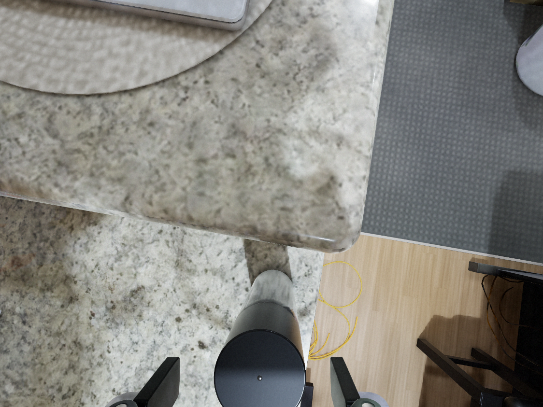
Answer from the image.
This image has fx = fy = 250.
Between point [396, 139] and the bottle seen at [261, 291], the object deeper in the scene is point [396, 139].
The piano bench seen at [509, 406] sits 719 millimetres from the camera.
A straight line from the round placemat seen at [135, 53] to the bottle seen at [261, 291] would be 227 millimetres long.
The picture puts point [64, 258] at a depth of 330 millimetres.
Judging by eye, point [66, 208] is 334 millimetres from the camera.
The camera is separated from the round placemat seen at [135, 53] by 214 millimetres.
